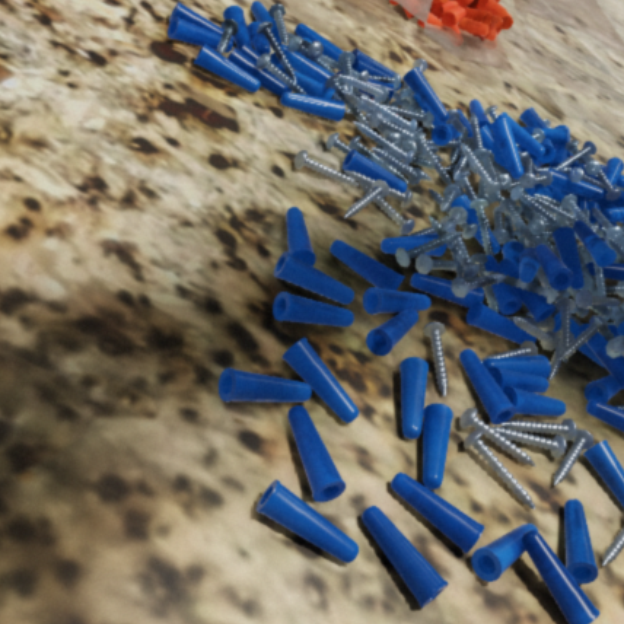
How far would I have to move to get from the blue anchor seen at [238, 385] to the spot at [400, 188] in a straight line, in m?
0.154 m

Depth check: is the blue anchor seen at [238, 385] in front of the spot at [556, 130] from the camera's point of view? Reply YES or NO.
YES

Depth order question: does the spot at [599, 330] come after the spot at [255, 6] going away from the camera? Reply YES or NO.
NO

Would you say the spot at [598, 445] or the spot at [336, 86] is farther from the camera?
The spot at [336, 86]

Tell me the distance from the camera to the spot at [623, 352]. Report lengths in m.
0.351 m

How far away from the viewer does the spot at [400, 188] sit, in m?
0.384 m

